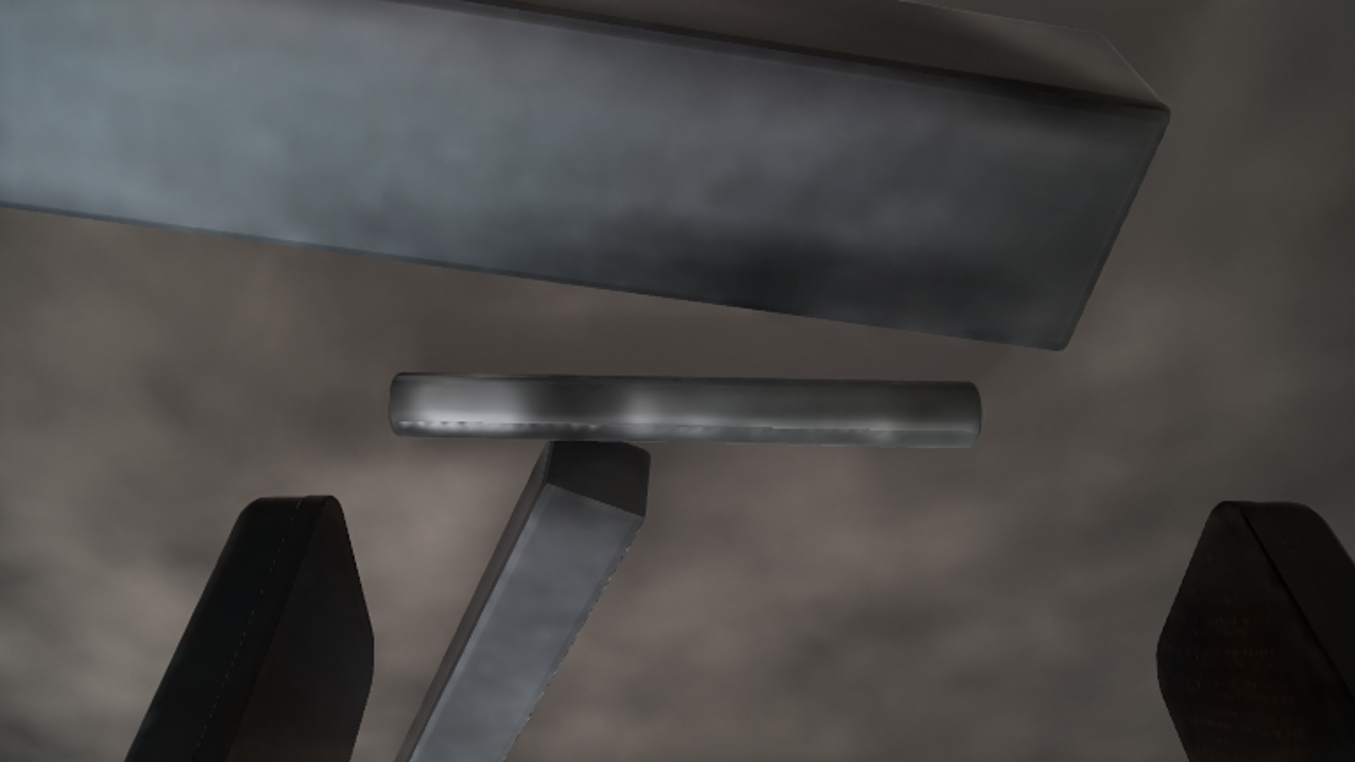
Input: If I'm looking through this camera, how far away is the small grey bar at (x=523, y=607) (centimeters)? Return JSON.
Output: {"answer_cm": 11.0}
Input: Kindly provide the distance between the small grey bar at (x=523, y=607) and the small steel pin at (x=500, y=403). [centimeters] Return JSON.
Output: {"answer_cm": 2.4}
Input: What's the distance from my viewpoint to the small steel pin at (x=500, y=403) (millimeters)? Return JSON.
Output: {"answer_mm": 99}
